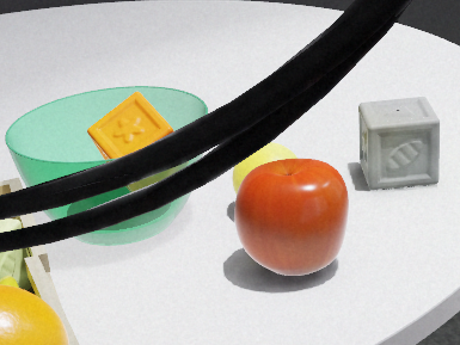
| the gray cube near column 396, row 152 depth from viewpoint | 30.0 in |
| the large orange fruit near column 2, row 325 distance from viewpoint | 19.3 in |
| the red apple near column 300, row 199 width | 2.9 in |
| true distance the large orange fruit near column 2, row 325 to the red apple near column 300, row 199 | 9.1 in |
